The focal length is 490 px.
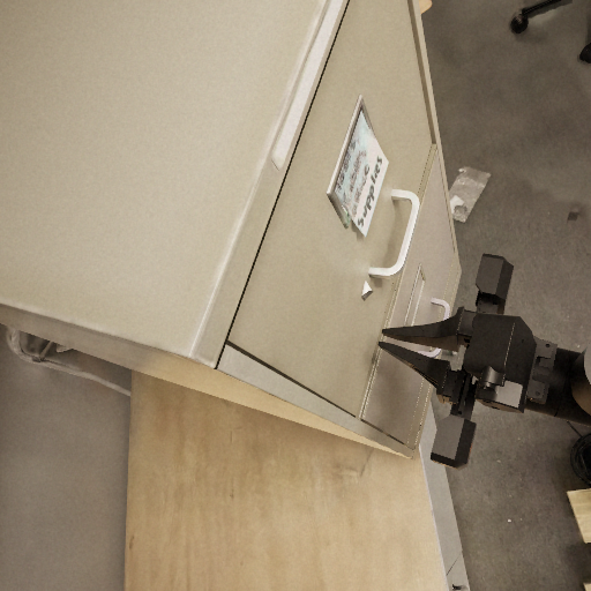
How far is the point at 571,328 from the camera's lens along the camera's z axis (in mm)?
1707

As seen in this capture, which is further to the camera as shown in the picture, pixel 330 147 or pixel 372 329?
pixel 372 329

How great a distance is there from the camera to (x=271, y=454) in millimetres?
1006

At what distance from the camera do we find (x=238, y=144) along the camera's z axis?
277 mm

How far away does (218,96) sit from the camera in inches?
11.72

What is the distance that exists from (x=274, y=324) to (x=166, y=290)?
0.084 metres

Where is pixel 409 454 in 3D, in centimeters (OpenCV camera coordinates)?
(19.2, 26.9, 83.7)

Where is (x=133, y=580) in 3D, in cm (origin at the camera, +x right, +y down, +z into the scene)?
(-33.2, 58.3, 101.4)

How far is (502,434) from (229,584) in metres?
1.098

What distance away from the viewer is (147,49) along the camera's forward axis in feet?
1.120

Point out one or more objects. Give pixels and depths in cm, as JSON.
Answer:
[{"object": "white paper note", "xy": [363, 157], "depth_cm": 40.2}, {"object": "flat grey packaging", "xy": [470, 185], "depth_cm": 202.8}]

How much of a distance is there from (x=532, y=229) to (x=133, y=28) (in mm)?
1831

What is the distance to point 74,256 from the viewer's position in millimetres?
292

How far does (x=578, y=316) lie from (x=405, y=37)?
1566mm

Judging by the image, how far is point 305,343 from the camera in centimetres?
37.0

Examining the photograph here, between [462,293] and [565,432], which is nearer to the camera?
[565,432]

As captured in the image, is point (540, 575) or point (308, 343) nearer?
point (308, 343)

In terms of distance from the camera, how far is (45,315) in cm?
28.4
